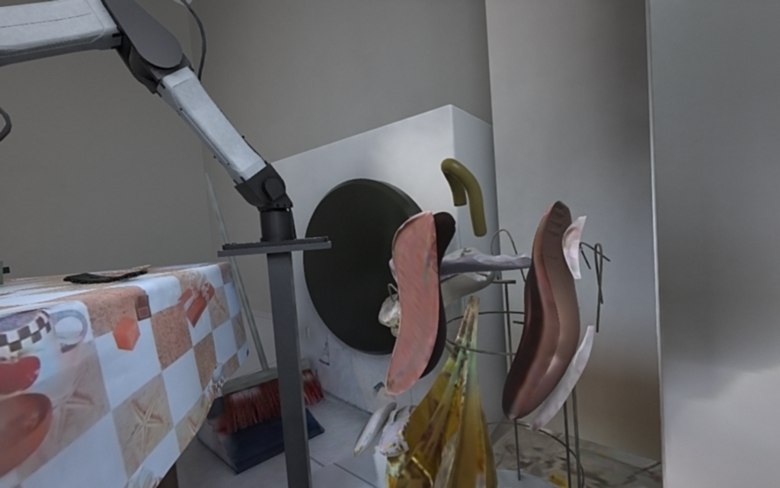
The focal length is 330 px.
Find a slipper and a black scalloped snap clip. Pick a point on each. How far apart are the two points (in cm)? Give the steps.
Slipper: at (423, 302), depth ≈ 36.1 cm
Black scalloped snap clip: at (82, 277), depth ≈ 35.1 cm
Offset in the image plane ≈ 36.9 cm
Depth offset = 36.1 - 35.1 = 1.0 cm
Straight-line distance = √(offset in the image plane² + depth offset²) = √(36.9² + 1.0²) = 36.9 cm
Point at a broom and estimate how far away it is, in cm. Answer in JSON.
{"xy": [251, 385], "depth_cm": 104.3}
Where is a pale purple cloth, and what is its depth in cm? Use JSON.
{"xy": [487, 264], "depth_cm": 44.7}
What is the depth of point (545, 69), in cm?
82.7
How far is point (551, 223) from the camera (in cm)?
32.6
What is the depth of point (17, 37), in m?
0.421
